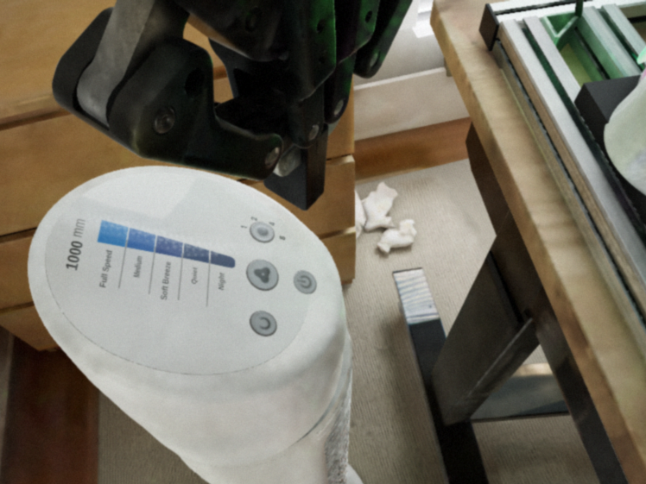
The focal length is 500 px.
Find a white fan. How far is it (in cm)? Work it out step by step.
Location: (178, 252)
Opposite edges: (63, 351), (346, 322)
Span in pixels = sqrt((346 - 63)^2 + (351 - 322)^2) = 284 px
Physical span: about 12.2 cm
Depth = focal length * physical span / span in pixels = 500 * 12.2 / 284 = 21.5 cm
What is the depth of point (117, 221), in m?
0.22
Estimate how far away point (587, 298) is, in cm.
39.4
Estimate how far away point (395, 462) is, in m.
1.05
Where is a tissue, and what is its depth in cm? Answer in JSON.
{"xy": [381, 201], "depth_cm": 135.6}
